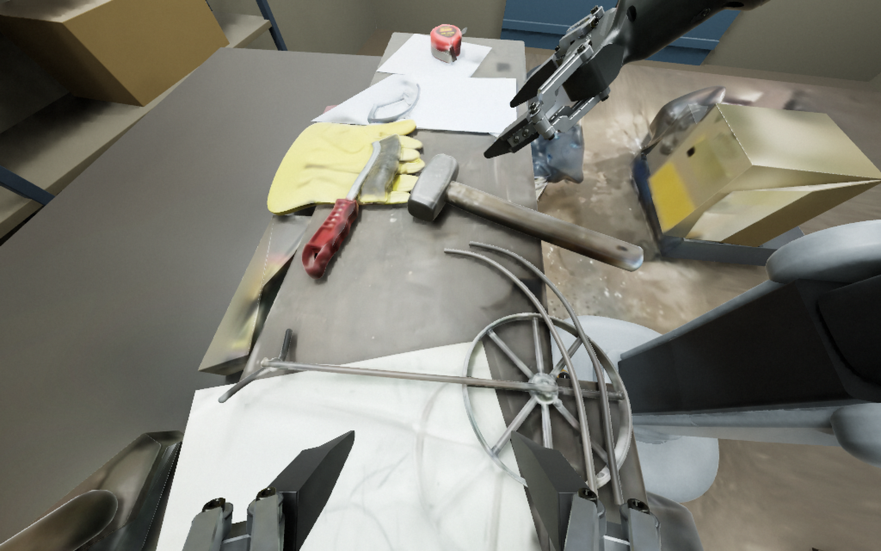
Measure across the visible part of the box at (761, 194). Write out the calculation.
Real span ≈ 57.7 cm
Edges: (757, 246), (770, 108)
Span in pixels = sqrt((770 - 757)^2 + (246 - 108)^2) = 139 px
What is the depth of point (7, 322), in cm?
33.4
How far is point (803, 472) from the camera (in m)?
0.963
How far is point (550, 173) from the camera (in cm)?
116.4
